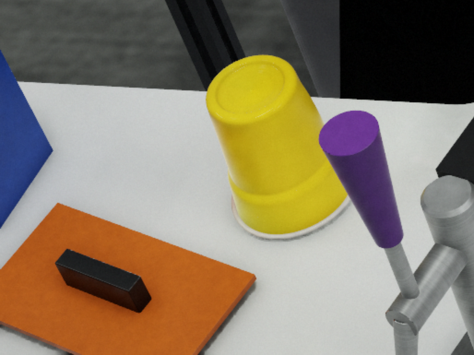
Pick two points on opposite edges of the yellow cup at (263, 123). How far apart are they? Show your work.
True size ≈ 10.3 cm
Edge pixels: (241, 59), (301, 235)
Size in the image = √((301 - 241)² + (235 - 59)²) = 186 px
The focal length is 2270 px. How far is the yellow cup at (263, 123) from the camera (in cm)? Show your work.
Distance from the camera = focal length · true size / size in the image = 2270 · 10.3 / 186 = 125.7 cm
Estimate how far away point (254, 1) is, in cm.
257.4
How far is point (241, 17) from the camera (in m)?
2.561
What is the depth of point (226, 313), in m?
1.220
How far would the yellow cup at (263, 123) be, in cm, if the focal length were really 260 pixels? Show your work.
Distance from the camera = focal length · true size / size in the image = 260 · 10.3 / 186 = 14.4 cm
